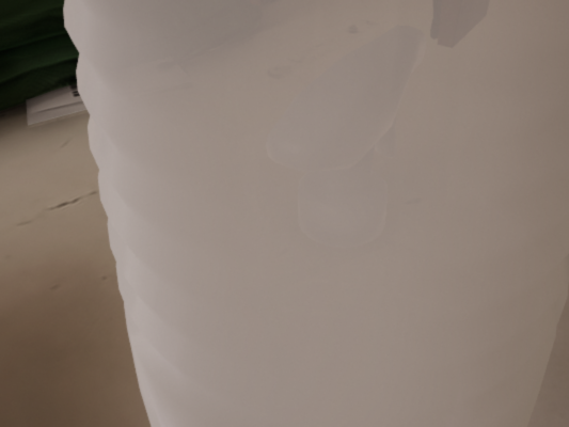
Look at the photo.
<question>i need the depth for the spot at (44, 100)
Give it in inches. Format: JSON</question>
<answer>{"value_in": 12.8}</answer>
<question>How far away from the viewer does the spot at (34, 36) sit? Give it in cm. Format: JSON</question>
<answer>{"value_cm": 32.0}</answer>
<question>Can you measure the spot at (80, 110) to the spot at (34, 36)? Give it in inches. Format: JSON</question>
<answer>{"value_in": 1.5}</answer>
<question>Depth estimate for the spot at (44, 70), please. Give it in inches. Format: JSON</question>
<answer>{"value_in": 12.8}</answer>
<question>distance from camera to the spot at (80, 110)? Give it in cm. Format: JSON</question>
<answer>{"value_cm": 31.7}</answer>
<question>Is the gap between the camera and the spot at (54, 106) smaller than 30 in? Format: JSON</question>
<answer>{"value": true}</answer>
